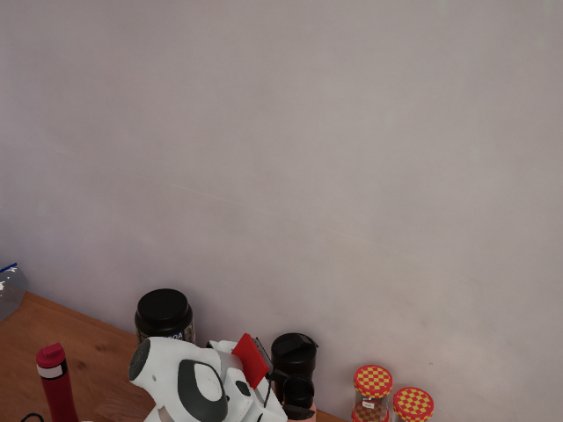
Input: Compute the depth of the red water bottle at (60, 392) in camera coordinates.
Output: 4.2 feet.
Input: Depth estimate for the glass jar at (373, 405), please.
Output: The glass jar at (373, 405) sits about 4.2 feet away.
Input: Judge whether the point at (400, 340) lies more than 9 feet away from the camera. Return a boolean.
Output: false
Input: How far away does the point at (64, 159) sit from the point where this was shot?
Output: That's 5.0 feet.
Input: Which is the far one, the point at (402, 209) or the point at (36, 386)?
Output: I'd go with the point at (36, 386).
